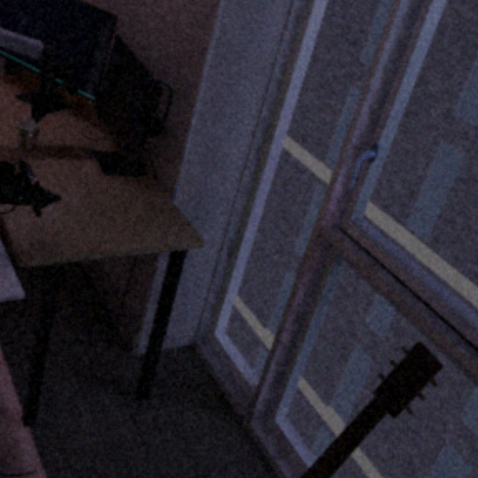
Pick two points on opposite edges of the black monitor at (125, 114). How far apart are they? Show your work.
True size ≈ 43.6 cm
Edge pixels: (114, 175), (136, 56)
Size in the image = √((136 − 114)² + (175 − 56)²) = 121 px
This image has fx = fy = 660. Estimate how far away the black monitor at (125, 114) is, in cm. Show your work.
Depth = focal length × true size ÷ size in the image = 660 × 43.6 ÷ 121 = 237.8 cm
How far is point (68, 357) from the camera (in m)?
2.54
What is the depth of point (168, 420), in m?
2.37
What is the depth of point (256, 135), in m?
2.35
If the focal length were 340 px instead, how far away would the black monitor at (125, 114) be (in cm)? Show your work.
Depth = focal length × true size ÷ size in the image = 340 × 43.6 ÷ 121 = 122.5 cm
